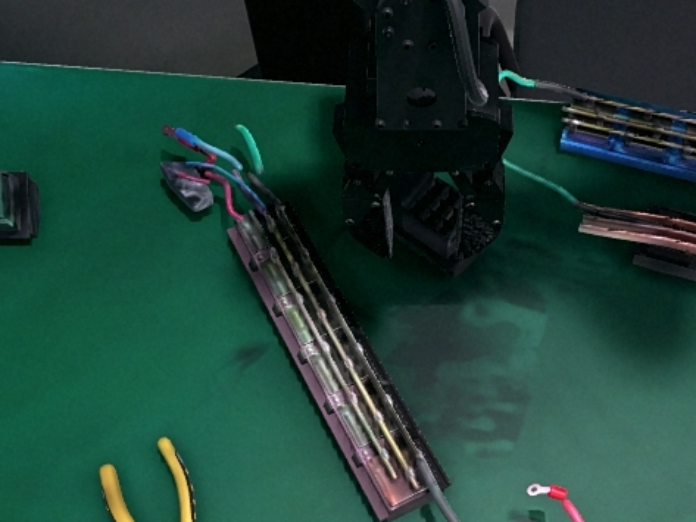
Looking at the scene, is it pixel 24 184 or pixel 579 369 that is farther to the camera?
pixel 24 184

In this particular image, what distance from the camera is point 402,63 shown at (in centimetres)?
41.8

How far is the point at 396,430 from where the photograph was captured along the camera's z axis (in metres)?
0.630

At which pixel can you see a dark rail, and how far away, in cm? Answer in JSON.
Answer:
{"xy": [409, 468], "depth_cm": 60.5}

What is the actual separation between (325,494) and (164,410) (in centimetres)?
12.9

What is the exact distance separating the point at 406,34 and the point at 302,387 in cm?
33.4

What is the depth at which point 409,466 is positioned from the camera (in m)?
0.606

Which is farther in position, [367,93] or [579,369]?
[579,369]

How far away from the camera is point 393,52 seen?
0.412 metres

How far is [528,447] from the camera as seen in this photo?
64.4 centimetres

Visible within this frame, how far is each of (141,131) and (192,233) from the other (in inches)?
4.33

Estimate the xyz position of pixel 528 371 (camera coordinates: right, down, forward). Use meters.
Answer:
(0.125, 0.076, 0.671)

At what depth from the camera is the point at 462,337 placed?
688 mm

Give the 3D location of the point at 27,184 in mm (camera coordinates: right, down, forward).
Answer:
(-242, -58, 744)

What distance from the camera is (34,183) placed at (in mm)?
758

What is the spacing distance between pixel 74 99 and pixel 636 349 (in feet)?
1.619

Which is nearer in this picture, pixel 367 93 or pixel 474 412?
pixel 367 93

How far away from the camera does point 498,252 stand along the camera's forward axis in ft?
2.361
